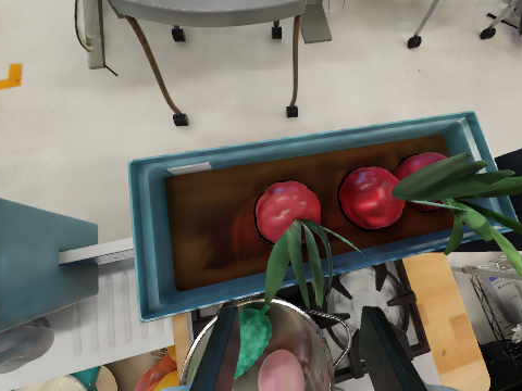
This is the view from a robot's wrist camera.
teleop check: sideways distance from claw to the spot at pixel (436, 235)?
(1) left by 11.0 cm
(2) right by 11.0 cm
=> 2
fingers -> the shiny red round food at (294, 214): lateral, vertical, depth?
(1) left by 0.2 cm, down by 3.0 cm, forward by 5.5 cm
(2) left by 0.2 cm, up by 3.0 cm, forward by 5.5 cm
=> 2
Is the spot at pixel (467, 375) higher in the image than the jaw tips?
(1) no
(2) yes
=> 1
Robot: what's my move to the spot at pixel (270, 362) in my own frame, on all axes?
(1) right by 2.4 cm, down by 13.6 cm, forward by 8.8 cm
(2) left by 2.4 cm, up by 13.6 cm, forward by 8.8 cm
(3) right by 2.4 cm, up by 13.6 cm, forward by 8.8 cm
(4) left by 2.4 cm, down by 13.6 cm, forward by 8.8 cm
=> 4
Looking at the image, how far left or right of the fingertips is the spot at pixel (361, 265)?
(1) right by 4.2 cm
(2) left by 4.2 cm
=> 1
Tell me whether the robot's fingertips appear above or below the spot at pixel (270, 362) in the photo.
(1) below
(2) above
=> 2
